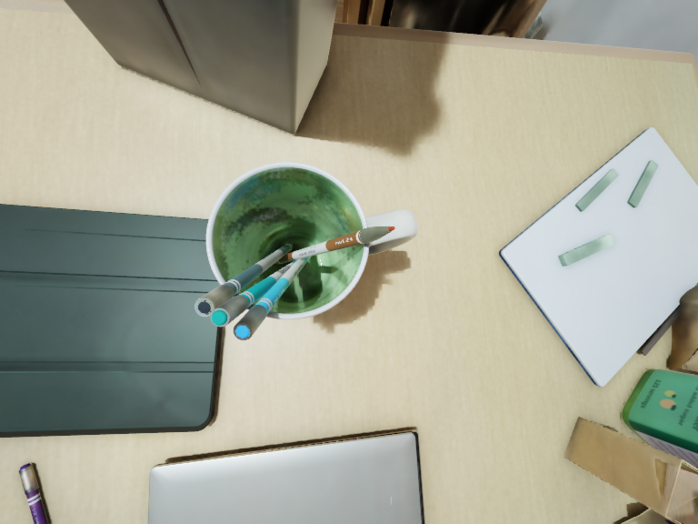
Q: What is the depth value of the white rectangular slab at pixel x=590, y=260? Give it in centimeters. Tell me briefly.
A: Looks like 34.7 cm.
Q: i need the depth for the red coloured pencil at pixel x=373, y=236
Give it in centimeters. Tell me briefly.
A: About 14.1 cm from the camera.
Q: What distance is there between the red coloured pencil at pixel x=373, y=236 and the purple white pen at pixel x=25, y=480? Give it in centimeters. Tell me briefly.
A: Around 34.2 cm, point to point.
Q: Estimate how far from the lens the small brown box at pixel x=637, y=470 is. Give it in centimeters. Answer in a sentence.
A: I'd estimate 25.8 cm.
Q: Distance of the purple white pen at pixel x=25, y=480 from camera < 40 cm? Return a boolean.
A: True
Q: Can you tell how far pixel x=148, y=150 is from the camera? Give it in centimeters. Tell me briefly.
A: Depth: 29.1 cm.
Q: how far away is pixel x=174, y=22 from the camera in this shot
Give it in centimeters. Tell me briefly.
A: Approximately 21.4 cm.
